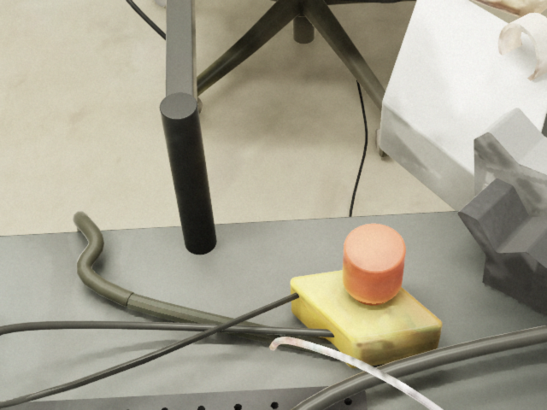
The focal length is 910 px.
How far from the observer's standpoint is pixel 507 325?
676mm

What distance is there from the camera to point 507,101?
0.773 m

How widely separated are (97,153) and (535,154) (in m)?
1.328

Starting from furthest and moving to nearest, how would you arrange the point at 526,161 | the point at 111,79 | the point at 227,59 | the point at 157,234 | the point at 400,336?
the point at 111,79 → the point at 227,59 → the point at 157,234 → the point at 526,161 → the point at 400,336

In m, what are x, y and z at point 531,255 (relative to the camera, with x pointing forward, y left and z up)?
(0.642, -0.182, -0.036)

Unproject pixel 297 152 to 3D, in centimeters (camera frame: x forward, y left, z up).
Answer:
(187.3, -4.8, 10.8)

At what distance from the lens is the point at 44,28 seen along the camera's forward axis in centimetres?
214.8

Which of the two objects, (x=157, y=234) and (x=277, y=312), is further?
(x=157, y=234)

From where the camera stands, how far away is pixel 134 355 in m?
0.671

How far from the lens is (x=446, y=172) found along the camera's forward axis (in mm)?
755

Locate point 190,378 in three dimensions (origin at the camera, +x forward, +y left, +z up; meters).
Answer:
(0.657, 0.060, -0.126)

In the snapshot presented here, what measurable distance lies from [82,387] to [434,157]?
337 millimetres

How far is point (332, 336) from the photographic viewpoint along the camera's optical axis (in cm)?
64.7

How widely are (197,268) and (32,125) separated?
133.1 cm

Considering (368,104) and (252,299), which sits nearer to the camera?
(252,299)

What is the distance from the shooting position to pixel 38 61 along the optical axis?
2.077m

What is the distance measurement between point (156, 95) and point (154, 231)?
4.222ft

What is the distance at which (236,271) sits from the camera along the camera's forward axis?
715 millimetres

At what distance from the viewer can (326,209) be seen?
5.829 feet

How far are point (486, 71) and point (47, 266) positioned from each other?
16.12 inches

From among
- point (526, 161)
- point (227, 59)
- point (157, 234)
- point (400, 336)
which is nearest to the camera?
point (400, 336)

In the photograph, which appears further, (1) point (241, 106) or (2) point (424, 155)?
(1) point (241, 106)

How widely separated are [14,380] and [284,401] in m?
0.199
